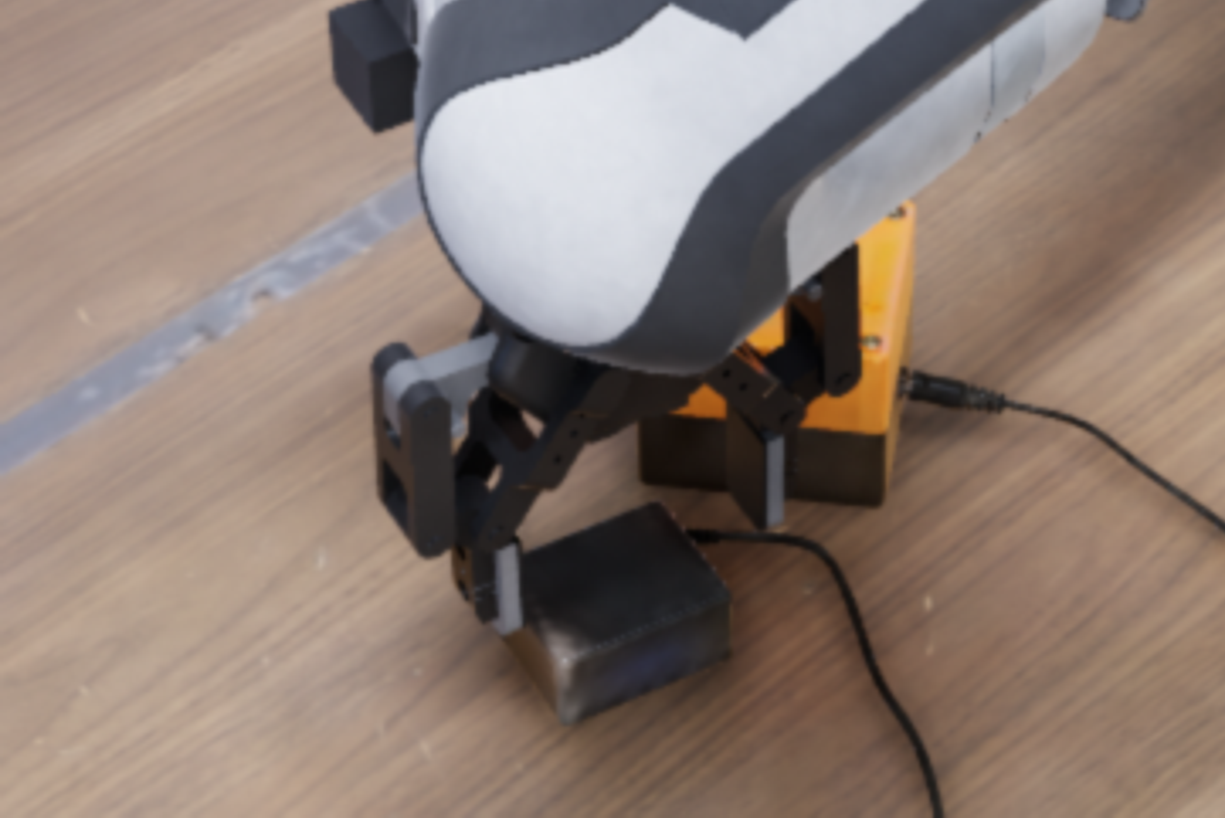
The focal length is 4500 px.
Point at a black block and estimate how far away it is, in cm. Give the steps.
Position in the image: (632, 582)
Edge pixels: (513, 652), (715, 572)
Span in the image = √((715 − 513)² + (652 − 572)²) = 217 px
Actual span ≈ 6.4 cm
Distance = focal length × actual span ÷ span in the image = 4500 × 6.4 ÷ 217 = 132.7 cm
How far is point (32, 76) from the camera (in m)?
1.507
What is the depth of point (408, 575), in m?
1.343
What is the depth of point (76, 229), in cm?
145.2
